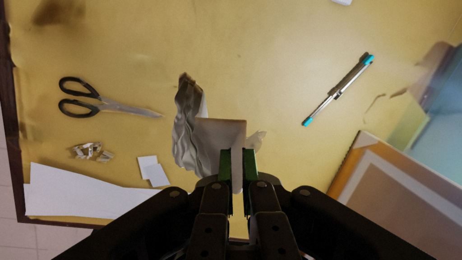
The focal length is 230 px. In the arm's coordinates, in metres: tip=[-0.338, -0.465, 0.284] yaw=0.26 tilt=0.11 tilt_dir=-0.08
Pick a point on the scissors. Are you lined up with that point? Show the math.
Scissors: pixel (101, 107)
Where the gripper would land: (215, 76)
Offset right in the image ~ -0.208 m
Offset up in the image ~ -0.051 m
Image right, in the arm's axes = (cos(yaw), sin(yaw)) = (cos(0.26), sin(0.26)) = (0.966, 0.257)
Image up, in the arm's axes = (-sin(yaw), cos(yaw)) = (-0.257, 0.966)
Move = offset right * image right + offset up * image up = -0.208 * (0.966, 0.257) + (-0.051) * (-0.257, 0.966) = (-0.188, -0.103) m
New position = tip + move = (-0.338, -0.465) + (-0.188, -0.103) = (-0.526, -0.568) m
Length of the move = sqrt((-0.188)**2 + (-0.103)**2) = 0.214 m
Lined up (within 0.02 m)? 0.214 >= 0.02, so no
